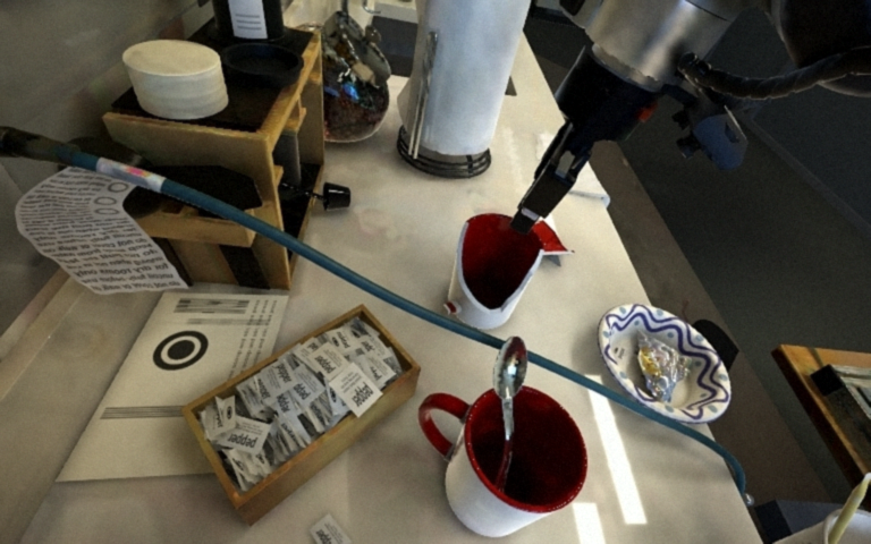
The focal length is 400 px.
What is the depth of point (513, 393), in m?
0.304
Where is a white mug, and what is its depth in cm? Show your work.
Pixel: (542, 474)
Endpoints: (445, 473), (576, 422)
Apparent span = sqrt((576 - 445)^2 + (473 - 422)^2) = 141 px
Actual span: about 11.6 cm
Distance = focal length * actual span / apparent span = 400 * 11.6 / 141 = 32.9 cm
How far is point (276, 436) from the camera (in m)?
0.308
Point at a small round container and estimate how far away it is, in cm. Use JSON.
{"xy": [196, 76], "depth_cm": 30.2}
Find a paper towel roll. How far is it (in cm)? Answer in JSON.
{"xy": [471, 122], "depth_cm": 59.9}
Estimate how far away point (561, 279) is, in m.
0.556
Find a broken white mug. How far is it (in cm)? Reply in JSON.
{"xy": [504, 269], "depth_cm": 49.7}
